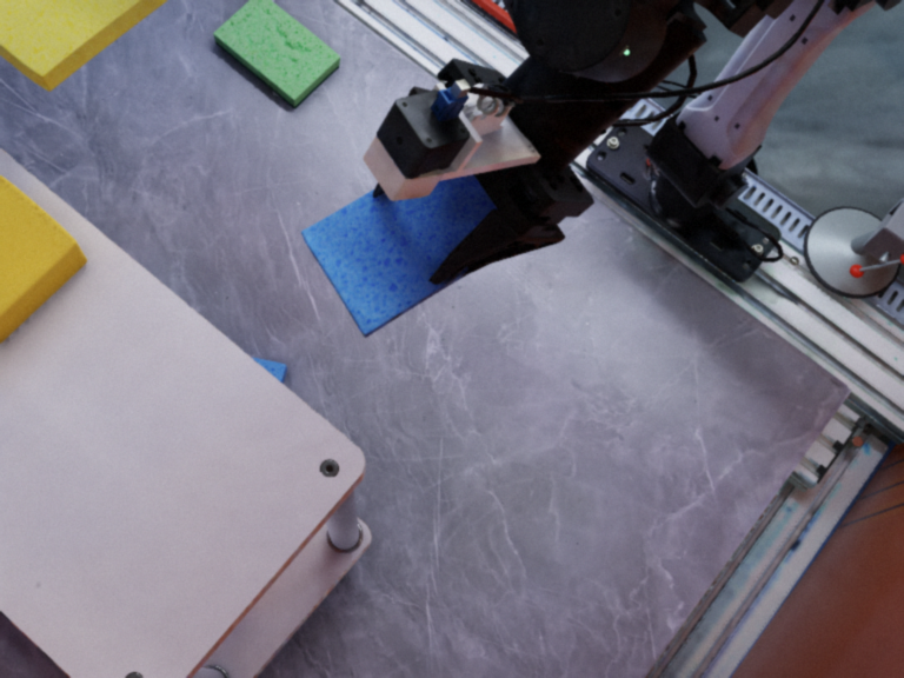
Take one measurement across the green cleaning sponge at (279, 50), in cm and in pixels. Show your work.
Physical span ≈ 11.7 cm
Edge pixels: (235, 14), (319, 84)
Span in pixels = √((319 - 235)² + (84 - 14)²) = 109 px
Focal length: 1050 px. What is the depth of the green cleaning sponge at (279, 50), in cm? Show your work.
Depth = focal length · physical span / span in pixels = 1050 · 11.7 / 109 = 112.7 cm
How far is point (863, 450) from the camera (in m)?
1.053
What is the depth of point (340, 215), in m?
0.635
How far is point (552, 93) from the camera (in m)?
0.555
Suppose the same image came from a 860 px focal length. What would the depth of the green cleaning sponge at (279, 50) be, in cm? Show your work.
Depth = focal length · physical span / span in pixels = 860 · 11.7 / 109 = 92.3 cm
